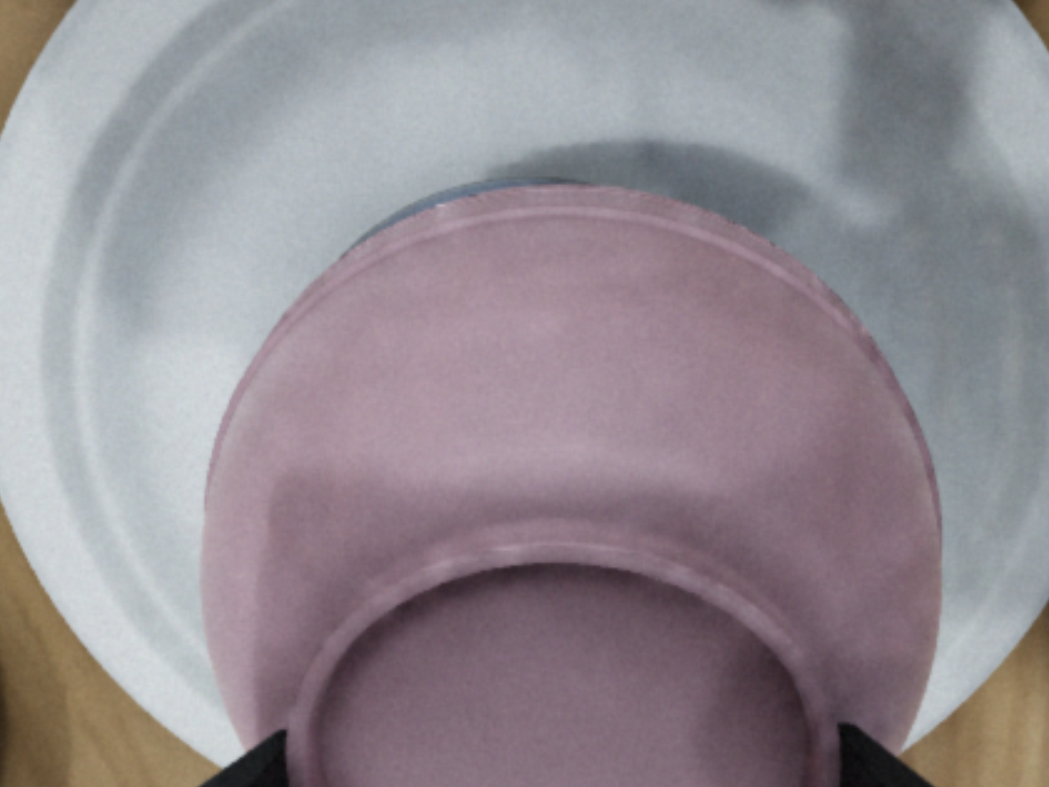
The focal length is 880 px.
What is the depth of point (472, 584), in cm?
9.9
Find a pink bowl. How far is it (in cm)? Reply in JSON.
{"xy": [659, 452], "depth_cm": 9.7}
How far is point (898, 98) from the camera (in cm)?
15.8
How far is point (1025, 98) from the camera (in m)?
0.150
